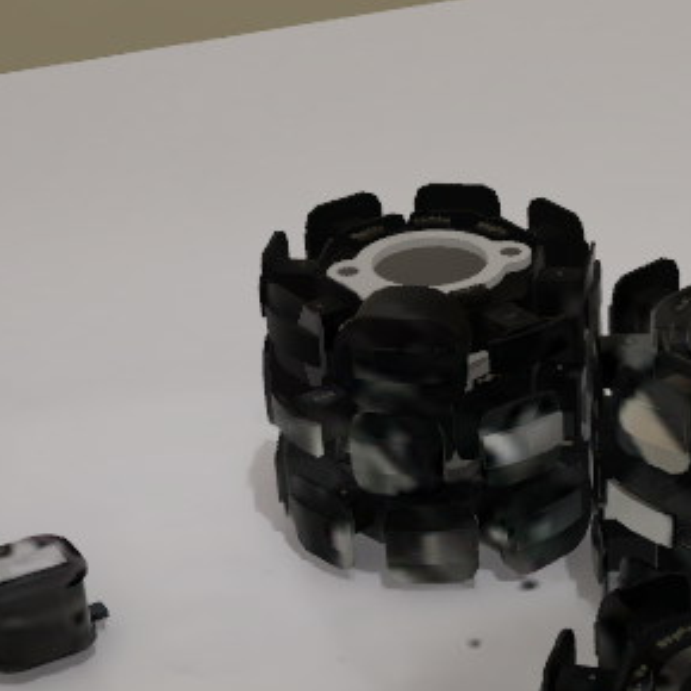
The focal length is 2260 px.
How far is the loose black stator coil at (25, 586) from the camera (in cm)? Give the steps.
Real size ≈ 3.1 cm
Edges: (11, 543), (50, 661)
Size in pixels = √((50 − 11)² + (661 − 543)²) = 124 px
Depth = focal length × real size / size in pixels = 2260 × 3.1 / 124 = 56.5 cm
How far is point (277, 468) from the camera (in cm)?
58.5
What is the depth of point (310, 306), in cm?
53.6
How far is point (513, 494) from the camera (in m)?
0.560
